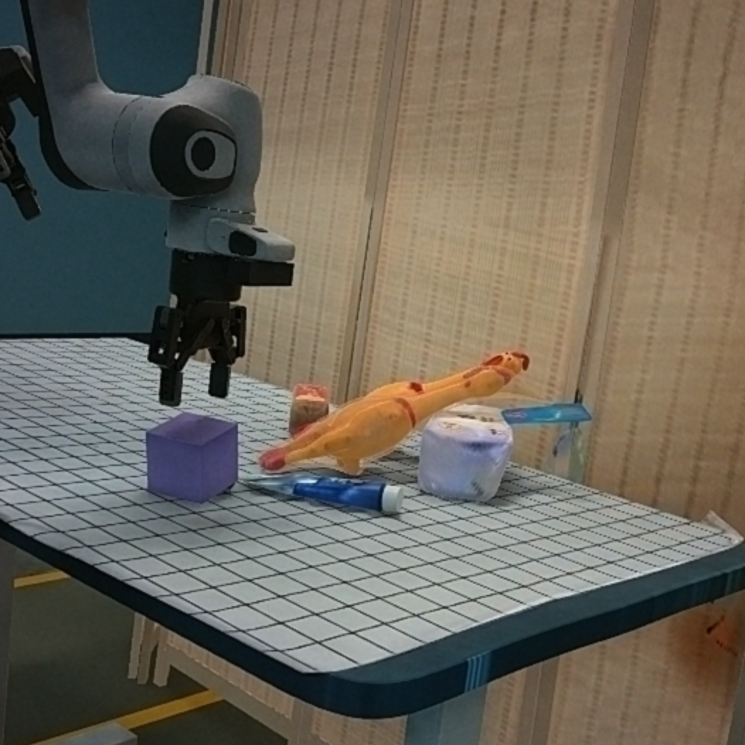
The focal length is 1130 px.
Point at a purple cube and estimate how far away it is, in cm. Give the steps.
Position in the image: (208, 451)
Opposite edges: (145, 458), (237, 458)
Size in the image = 237 - 145 = 92 px
Actual size ≈ 9.8 cm
Depth = focal length × actual size / size in the image = 1130 × 9.8 / 92 = 120.4 cm
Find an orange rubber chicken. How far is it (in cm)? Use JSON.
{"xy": [370, 439], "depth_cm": 140.0}
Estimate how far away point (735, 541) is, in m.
1.389
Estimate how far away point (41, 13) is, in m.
1.036
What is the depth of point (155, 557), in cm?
104.0
